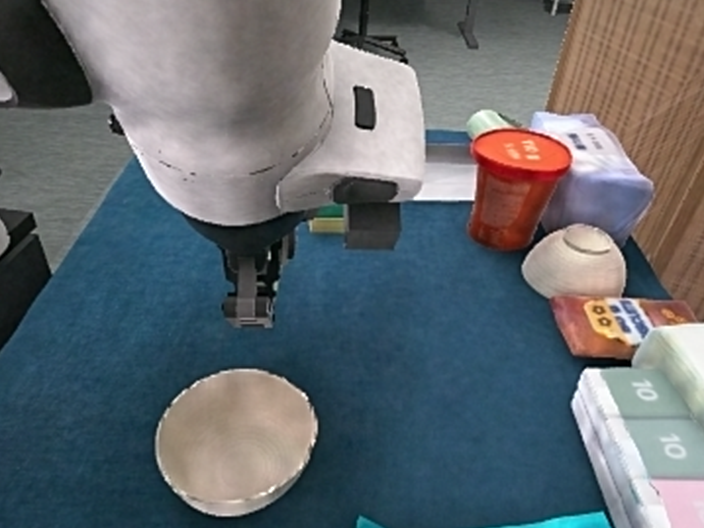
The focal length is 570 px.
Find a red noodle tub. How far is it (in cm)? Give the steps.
Location: (491, 222)
Edge pixels: (472, 204), (542, 215)
Size in the image = √((542 - 472)² + (215 - 204)²) = 71 px
True size ≈ 8.5 cm
Distance from the camera = focal length × true size / size in the image = 570 × 8.5 / 71 = 68.2 cm
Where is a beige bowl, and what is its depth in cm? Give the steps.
Location: (201, 434)
Edge pixels: (179, 496), (291, 384)
Size in the image = √((291 - 179)² + (496 - 384)²) = 158 px
True size ≈ 11.5 cm
Distance from the camera = focal length × true size / size in the image = 570 × 11.5 / 158 = 41.5 cm
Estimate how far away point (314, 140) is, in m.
0.23
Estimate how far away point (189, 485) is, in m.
0.41
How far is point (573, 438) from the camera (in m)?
0.49
